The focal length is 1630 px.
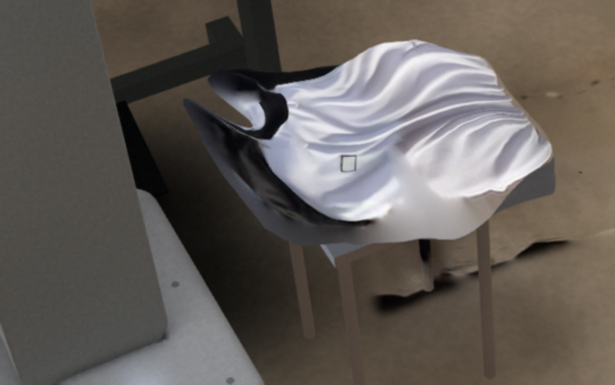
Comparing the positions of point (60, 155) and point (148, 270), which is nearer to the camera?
point (60, 155)

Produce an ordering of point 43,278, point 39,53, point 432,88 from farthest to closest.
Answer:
point 432,88
point 43,278
point 39,53

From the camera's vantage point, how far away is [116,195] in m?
2.141

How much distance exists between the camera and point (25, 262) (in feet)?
7.032

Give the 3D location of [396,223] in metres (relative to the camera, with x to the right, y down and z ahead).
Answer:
(0.119, 0.042, 2.182)

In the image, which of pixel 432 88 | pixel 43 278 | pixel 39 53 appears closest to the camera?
pixel 39 53

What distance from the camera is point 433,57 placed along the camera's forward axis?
2.399 metres

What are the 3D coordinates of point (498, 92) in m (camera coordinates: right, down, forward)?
(0.278, -0.145, 2.372)

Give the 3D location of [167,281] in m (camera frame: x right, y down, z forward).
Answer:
(-0.208, 0.132, 2.428)

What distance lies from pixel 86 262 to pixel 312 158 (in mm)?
345

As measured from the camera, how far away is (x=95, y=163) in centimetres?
209.4

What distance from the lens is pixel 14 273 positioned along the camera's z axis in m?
2.148

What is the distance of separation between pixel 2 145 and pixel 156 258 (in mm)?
501

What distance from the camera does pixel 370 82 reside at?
2.396 meters

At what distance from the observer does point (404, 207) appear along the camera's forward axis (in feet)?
7.209

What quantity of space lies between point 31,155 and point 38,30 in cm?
18.2

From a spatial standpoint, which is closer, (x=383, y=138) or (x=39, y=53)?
(x=39, y=53)

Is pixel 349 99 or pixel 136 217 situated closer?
pixel 136 217

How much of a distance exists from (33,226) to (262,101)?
434 millimetres

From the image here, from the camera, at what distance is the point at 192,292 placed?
7.895 ft

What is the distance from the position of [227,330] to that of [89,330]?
0.203 meters

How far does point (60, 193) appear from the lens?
6.887 ft

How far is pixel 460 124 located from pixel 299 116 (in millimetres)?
238
